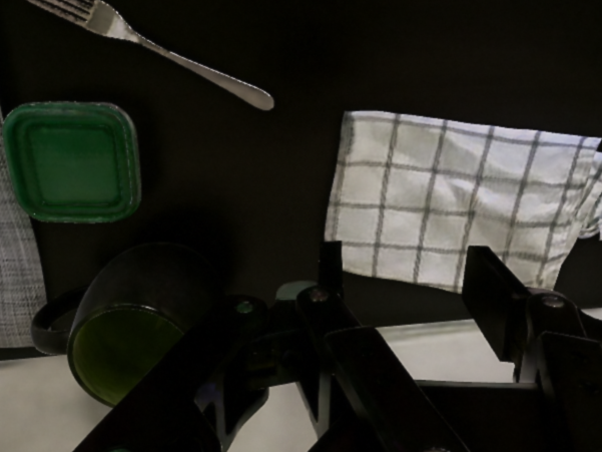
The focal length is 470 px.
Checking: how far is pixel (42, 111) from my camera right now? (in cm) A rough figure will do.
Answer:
Around 33cm.
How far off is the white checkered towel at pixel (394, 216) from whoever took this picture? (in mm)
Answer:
I'd say 393mm.
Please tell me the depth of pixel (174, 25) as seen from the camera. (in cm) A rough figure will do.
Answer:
Depth: 34cm.
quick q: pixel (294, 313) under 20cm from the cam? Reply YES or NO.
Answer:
YES
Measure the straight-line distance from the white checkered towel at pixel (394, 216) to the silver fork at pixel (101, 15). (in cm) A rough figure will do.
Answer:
27cm
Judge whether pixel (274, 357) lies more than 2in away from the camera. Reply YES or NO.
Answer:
YES
